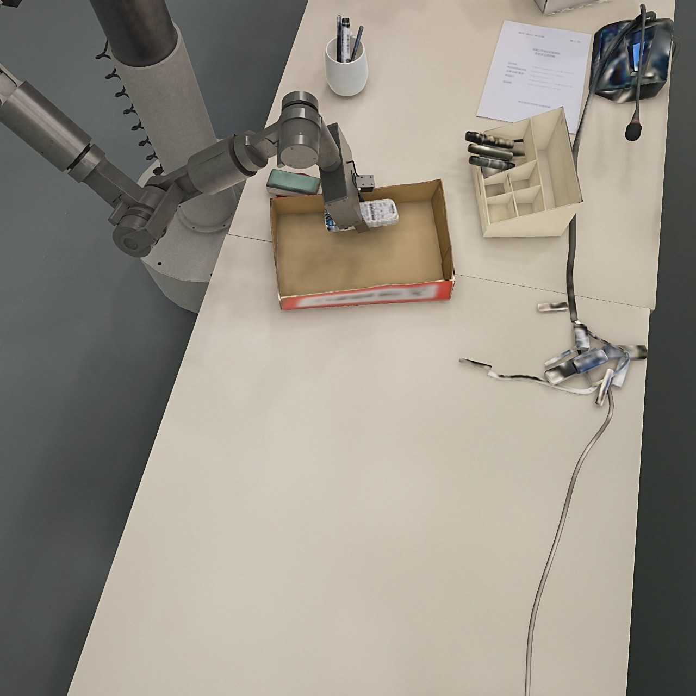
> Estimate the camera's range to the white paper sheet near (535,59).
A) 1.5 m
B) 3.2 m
A
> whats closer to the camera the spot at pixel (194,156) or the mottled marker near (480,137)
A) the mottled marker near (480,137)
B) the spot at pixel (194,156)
B
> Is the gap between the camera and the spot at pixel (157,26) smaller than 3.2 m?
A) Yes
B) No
A
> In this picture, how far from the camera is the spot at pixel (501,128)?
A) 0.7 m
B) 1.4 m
B
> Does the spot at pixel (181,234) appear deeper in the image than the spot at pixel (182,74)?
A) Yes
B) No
A
